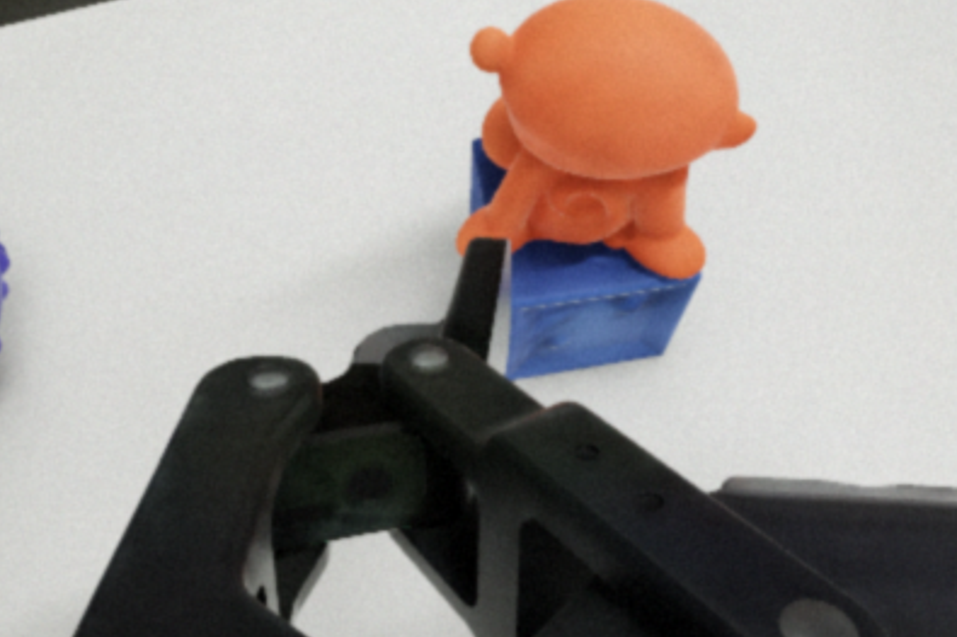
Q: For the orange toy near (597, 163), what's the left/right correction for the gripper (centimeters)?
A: 2.7 cm to the left
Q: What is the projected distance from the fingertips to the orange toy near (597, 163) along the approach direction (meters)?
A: 0.026 m
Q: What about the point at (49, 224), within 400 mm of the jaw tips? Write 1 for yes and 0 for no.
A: 1
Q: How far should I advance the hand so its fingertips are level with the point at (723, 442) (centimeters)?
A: 7.2 cm
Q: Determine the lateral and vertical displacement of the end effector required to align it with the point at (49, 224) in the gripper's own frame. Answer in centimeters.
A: 20.1 cm to the left, 4.4 cm down
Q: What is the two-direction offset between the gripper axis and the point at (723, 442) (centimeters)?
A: 1.4 cm to the right, 9.5 cm down
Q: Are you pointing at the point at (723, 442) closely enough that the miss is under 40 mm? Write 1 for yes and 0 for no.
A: 0
